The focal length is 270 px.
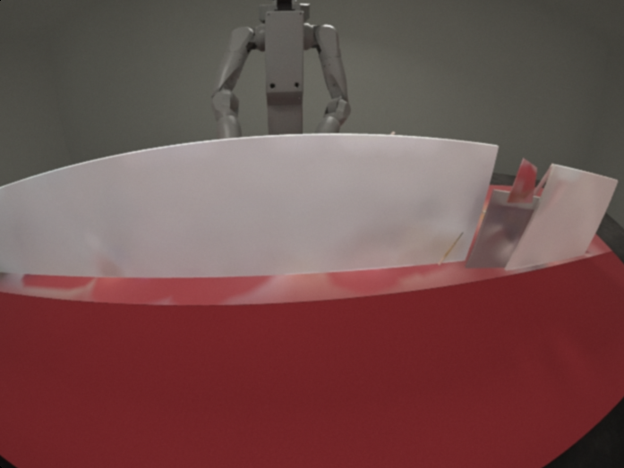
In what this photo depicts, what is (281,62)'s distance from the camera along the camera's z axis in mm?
1134

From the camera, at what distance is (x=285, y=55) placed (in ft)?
3.666

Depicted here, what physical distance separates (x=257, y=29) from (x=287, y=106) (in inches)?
17.53

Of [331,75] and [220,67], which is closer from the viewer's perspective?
[220,67]

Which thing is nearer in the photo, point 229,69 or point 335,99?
point 229,69

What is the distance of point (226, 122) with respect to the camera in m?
1.016

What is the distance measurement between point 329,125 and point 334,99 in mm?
210

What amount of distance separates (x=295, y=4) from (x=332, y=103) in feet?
1.971

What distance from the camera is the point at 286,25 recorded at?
3.373 ft

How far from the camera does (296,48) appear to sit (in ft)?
3.615

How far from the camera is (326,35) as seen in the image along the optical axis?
113.4cm

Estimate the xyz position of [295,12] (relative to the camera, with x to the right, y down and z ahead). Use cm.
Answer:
(-8.8, -103.3, 99.4)

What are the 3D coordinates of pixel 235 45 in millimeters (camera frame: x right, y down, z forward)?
(-380, -914, 1082)

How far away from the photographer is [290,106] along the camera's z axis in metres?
1.322

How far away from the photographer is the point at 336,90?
1.269m

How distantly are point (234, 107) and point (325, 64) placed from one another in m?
0.520

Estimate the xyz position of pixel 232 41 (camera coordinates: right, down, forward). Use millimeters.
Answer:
(-402, -942, 1082)

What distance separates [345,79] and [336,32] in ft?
0.868

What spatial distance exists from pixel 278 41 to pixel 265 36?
0.233ft

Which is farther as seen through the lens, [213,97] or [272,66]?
[272,66]

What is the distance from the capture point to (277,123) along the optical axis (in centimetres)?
136.7
